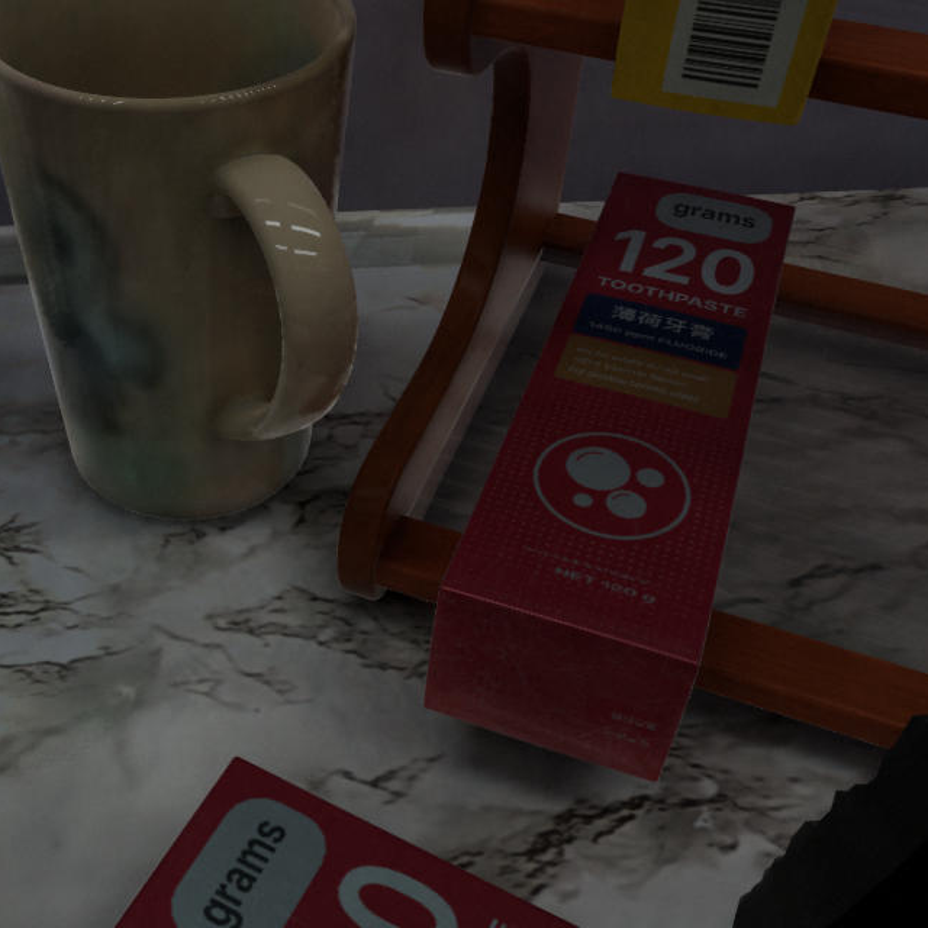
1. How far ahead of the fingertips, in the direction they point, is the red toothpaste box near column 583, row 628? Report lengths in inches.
6.4 in more.
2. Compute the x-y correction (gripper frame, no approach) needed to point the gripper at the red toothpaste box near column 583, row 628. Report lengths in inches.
The sideways and vertical offset from the gripper's axis to the red toothpaste box near column 583, row 628 is 2.2 in right and 1.0 in down.
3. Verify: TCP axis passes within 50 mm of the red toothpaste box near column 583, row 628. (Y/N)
N.
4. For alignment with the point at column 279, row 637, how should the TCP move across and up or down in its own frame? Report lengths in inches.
The sideways and vertical offset from the gripper's axis to the point at column 279, row 637 is 0.4 in left and 1.9 in down.
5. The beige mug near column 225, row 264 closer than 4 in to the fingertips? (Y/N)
N.
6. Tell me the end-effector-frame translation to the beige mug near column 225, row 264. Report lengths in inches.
The gripper should go 0.9 in left, 2.0 in up and 8.6 in forward.
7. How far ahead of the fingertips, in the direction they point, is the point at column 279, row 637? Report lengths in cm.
24.3 cm.
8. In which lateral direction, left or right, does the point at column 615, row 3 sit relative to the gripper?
From what I can see, right.
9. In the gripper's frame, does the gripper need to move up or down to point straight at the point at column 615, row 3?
For pointing at the point at column 615, row 3, the required vertical shift in the gripper's own frame is up.
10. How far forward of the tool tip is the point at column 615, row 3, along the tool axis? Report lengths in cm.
It's 18.0 cm.
